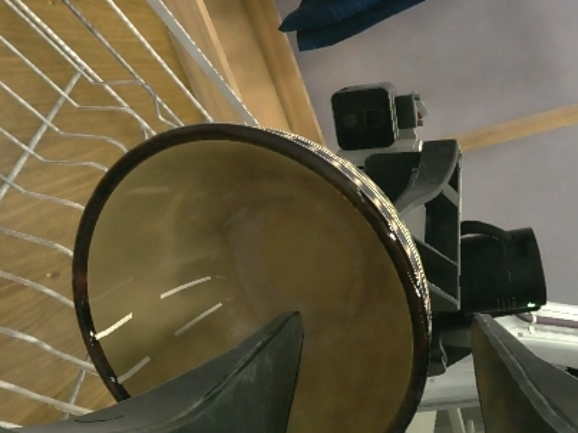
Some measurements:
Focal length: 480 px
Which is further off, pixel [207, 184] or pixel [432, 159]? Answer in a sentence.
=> Pixel [432, 159] is farther.
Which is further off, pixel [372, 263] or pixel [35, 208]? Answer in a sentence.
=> Pixel [35, 208] is farther.
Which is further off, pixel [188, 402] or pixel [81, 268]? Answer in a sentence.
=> Pixel [81, 268] is farther.
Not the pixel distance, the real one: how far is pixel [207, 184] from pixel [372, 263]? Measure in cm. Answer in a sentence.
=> It comes to 6.5 cm.
